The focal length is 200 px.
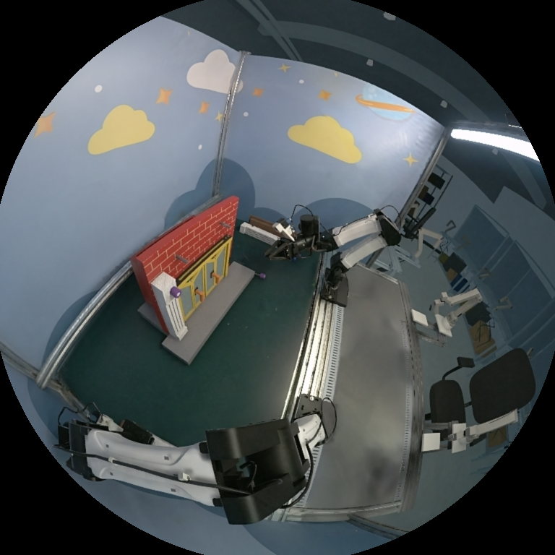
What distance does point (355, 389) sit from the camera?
576mm

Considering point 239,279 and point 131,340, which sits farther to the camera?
point 239,279

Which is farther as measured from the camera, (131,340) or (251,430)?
(131,340)

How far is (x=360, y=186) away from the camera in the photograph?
0.84m

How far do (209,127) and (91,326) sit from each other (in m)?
0.96

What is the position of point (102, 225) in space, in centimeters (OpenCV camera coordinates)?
(-53.5, -15.8, 42.1)

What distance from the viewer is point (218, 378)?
0.51m

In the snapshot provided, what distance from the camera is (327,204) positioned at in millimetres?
955

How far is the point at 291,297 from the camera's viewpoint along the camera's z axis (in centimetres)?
79.3

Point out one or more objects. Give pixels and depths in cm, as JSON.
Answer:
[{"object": "red toy structure", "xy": [180, 245], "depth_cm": 40.8}, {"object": "door leaf", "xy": [208, 286], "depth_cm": 63.7}, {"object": "pilaster", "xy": [271, 240], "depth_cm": 97.6}, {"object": "track", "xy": [222, 241], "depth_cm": 59.7}]

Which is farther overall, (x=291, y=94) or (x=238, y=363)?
(x=291, y=94)

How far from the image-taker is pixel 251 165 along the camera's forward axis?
915mm

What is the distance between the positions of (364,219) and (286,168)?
489 millimetres

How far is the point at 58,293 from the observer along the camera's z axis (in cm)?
31.1

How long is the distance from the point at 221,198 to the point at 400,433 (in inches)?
56.87

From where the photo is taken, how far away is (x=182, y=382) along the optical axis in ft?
1.52

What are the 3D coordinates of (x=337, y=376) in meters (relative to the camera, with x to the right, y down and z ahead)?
(0.204, 0.340, 0.597)

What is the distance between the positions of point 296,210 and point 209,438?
104.9cm
